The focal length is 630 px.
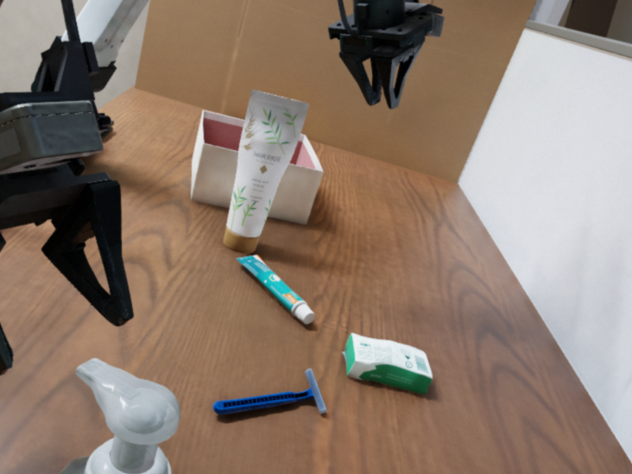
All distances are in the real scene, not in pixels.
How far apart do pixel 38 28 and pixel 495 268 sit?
1131 millimetres

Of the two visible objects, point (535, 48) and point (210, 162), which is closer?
point (210, 162)

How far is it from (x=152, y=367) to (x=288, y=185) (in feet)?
1.511

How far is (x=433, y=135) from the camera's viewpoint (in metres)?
1.491

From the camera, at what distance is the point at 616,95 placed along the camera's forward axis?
0.948 metres

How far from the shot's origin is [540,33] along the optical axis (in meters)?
1.309

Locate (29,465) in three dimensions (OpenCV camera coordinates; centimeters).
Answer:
(-20.6, 16.5, 42.9)

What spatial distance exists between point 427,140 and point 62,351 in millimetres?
1112

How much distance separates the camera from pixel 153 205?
2.937 ft

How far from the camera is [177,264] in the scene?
762mm

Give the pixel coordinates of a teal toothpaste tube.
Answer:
(270, 283)

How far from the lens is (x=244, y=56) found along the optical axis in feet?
4.672

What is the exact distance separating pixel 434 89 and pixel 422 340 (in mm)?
824

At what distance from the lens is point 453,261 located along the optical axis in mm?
1059

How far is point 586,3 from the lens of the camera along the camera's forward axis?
1.230 m

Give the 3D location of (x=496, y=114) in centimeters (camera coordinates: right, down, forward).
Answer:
(39.1, -26.6, 142.1)

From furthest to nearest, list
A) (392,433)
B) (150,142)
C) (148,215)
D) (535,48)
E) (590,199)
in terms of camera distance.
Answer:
(535,48), (150,142), (590,199), (148,215), (392,433)

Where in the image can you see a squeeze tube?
[262, 129]

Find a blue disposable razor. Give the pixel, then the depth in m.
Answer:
(246, 406), 0.548 m

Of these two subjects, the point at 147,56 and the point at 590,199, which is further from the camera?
the point at 147,56
